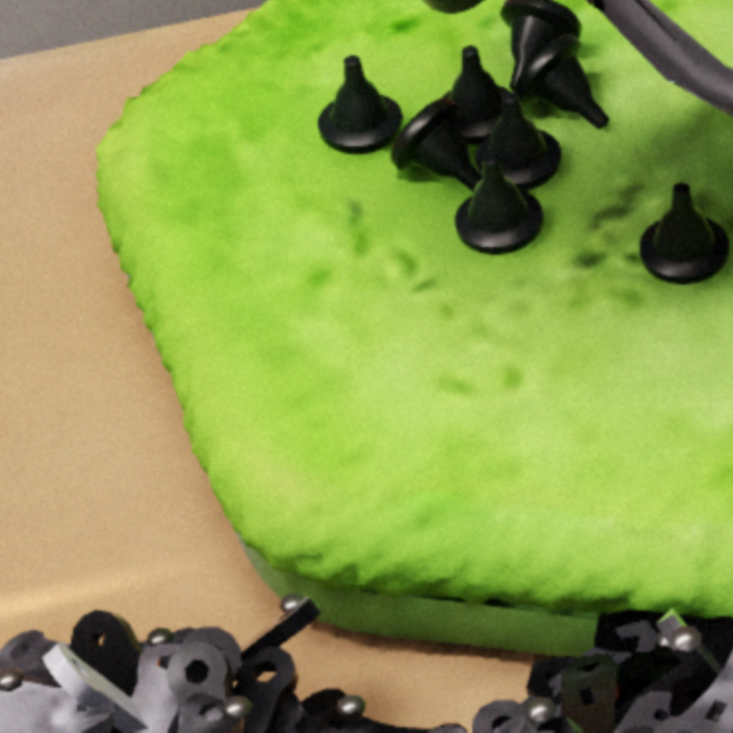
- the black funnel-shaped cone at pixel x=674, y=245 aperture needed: 14 millimeters.
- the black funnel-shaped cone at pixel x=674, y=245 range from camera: 545 millimeters.
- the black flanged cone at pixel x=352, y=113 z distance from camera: 575 millimeters.
